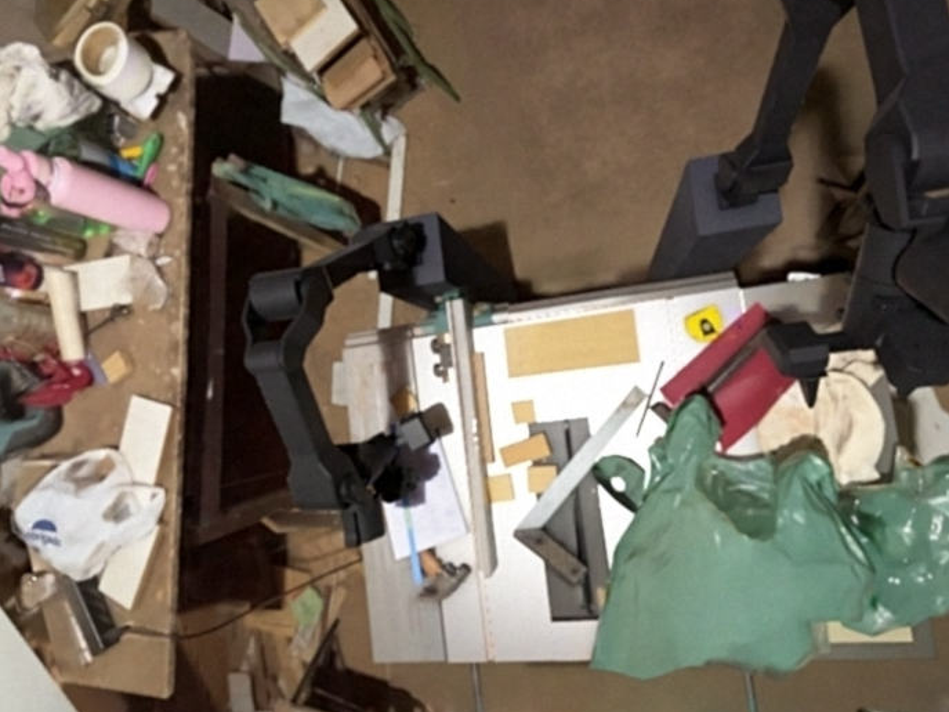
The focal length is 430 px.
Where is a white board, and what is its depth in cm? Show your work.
Pixel: (158, 426)
Opposite edges: (136, 482), (157, 399)
Size in pixels = sqrt((157 - 136)^2 + (482 - 399)^2) = 86 px
Real size ≈ 18.8 cm
Depth = focal length * real size / size in pixels = 430 * 18.8 / 86 = 94.0 cm
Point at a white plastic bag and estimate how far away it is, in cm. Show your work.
Pixel: (72, 501)
Opposite edges: (51, 472), (122, 543)
Size in pixels = sqrt((122 - 51)^2 + (543 - 472)^2) = 100 px
Real size ≈ 19.9 cm
Depth = focal length * real size / size in pixels = 430 * 19.9 / 100 = 85.6 cm
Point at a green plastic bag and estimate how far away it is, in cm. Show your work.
Pixel: (696, 523)
Opposite edges: (771, 680), (820, 453)
Size in pixels = sqrt((820 - 771)^2 + (680 - 453)^2) = 232 px
Real size ≈ 31.3 cm
Depth = focal length * real size / size in pixels = 430 * 31.3 / 232 = 58.0 cm
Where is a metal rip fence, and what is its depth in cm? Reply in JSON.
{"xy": [460, 306], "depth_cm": 79.1}
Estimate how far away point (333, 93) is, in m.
1.420
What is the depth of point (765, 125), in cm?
56.3
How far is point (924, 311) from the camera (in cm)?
36.7
